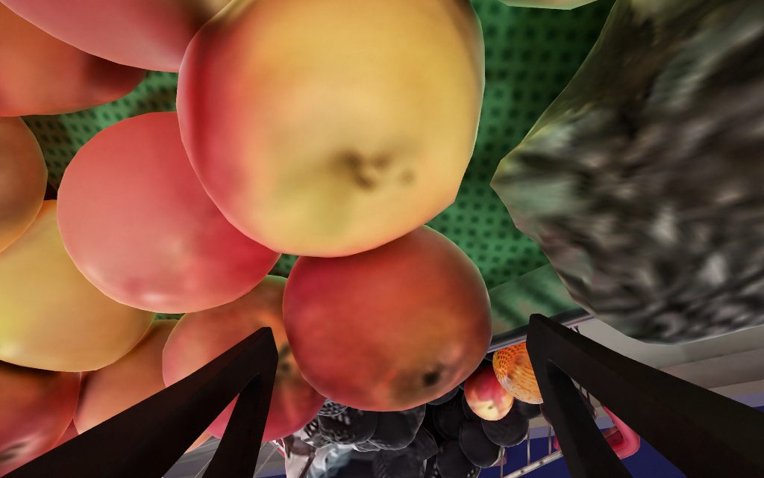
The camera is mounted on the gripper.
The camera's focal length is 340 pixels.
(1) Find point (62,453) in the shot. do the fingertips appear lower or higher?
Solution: higher
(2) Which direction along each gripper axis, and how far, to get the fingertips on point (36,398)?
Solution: 14.8 centimetres left; 4.1 centimetres down; 0.8 centimetres forward
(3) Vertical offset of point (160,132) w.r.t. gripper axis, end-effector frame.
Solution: 6.2 centimetres up
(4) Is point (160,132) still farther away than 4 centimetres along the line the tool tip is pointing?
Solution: no
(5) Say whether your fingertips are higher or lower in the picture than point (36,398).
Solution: higher
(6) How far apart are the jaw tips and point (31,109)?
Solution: about 13.2 centimetres
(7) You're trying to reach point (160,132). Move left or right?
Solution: left
